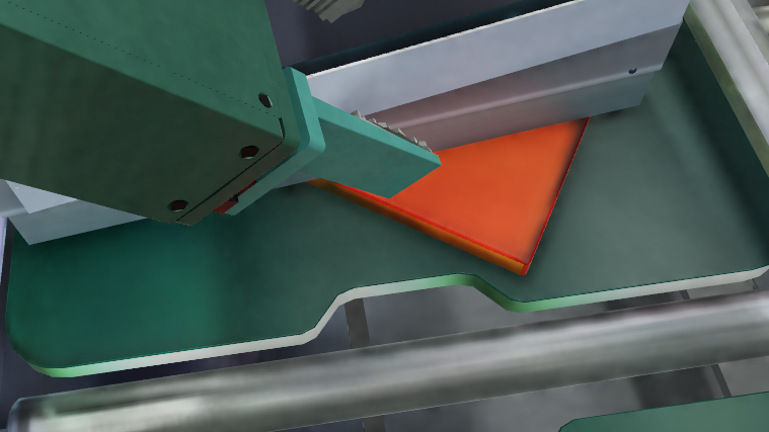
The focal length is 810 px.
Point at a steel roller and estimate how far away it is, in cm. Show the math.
Location: (635, 354)
Opposite edges: (408, 341), (419, 409)
Apparent size = √((419 − 408)² + (409 − 341)²) = 69 px
Physical size ≈ 3.9 cm
Depth = focal length × physical size ÷ apparent size = 810 × 3.9 ÷ 69 = 45.8 cm
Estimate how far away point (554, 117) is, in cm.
51.7
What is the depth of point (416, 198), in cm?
49.6
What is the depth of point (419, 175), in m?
0.28
